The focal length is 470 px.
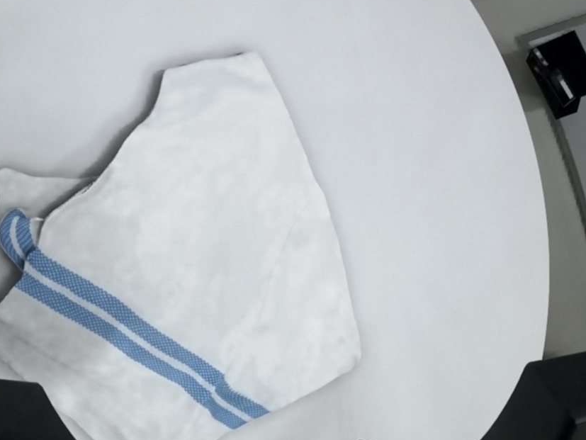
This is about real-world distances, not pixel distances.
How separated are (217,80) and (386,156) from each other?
19.4 centimetres

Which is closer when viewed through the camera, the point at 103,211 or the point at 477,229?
the point at 103,211

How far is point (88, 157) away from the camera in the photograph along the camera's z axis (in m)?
0.257

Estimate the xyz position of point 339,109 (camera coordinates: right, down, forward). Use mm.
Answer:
(41, -95, 399)

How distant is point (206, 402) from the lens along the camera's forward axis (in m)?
0.276

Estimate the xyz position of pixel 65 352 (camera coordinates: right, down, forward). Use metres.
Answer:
(-0.119, 0.071, 0.223)

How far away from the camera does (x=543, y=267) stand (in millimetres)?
686

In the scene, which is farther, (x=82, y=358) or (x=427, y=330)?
(x=427, y=330)

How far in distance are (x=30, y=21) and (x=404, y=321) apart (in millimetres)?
391

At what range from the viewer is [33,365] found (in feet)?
0.714

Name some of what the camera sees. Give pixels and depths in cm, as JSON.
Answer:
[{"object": "white cloth", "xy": [186, 268], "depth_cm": 27.3}]

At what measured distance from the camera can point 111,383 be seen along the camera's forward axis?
24.0 cm

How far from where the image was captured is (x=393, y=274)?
16.74 inches

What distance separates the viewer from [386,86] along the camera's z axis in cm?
44.8

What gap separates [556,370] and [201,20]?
0.329 m

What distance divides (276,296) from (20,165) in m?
0.184

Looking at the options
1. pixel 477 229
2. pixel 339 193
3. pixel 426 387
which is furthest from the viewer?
pixel 477 229

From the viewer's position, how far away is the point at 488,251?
0.555 metres
